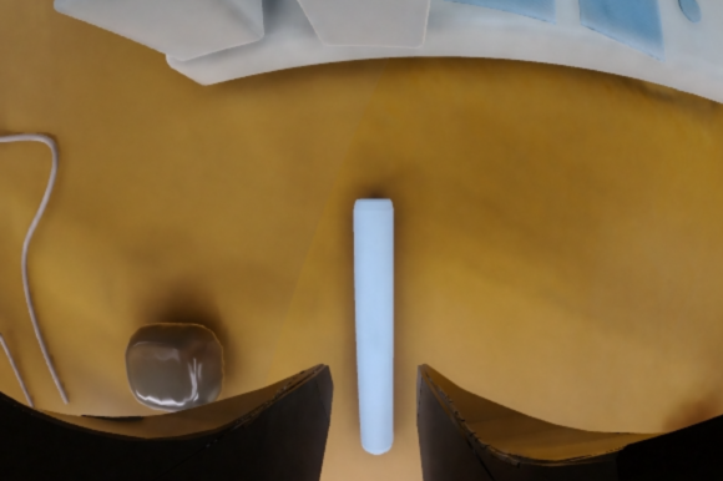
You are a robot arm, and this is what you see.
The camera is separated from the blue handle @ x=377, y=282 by 12.2cm.
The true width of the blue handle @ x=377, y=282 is 1.3cm.
